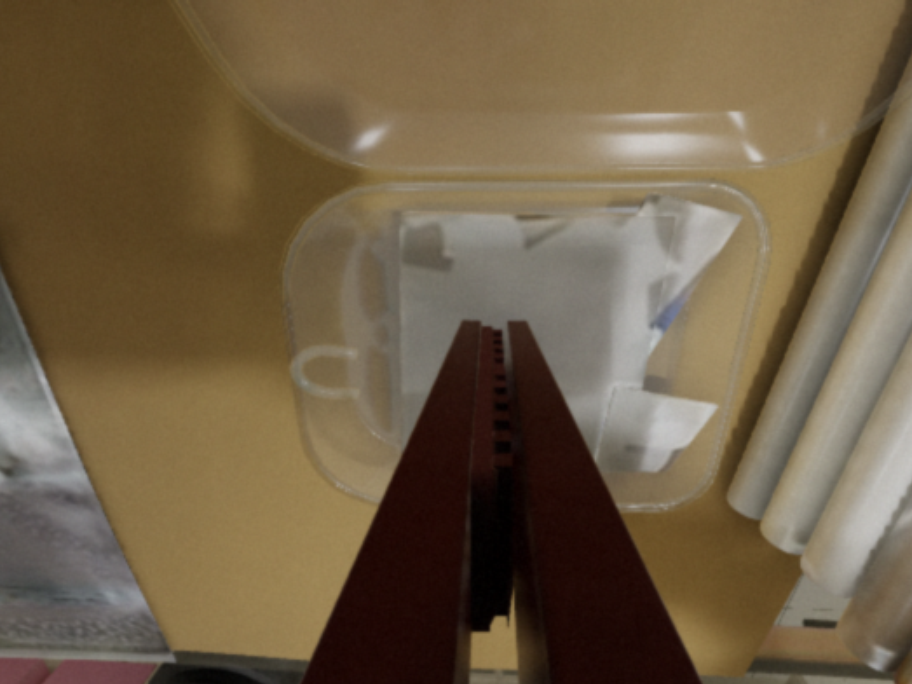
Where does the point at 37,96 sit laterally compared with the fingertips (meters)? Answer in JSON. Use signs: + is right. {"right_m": -0.128}
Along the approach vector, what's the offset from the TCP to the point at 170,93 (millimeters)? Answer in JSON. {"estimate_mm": 57}
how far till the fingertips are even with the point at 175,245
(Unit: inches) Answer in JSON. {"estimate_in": 2.3}
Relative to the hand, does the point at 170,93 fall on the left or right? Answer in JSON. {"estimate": "left"}
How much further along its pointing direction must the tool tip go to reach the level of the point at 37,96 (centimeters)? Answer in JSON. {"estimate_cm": 5.7}
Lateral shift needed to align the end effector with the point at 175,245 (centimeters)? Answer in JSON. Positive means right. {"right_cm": -10.1}
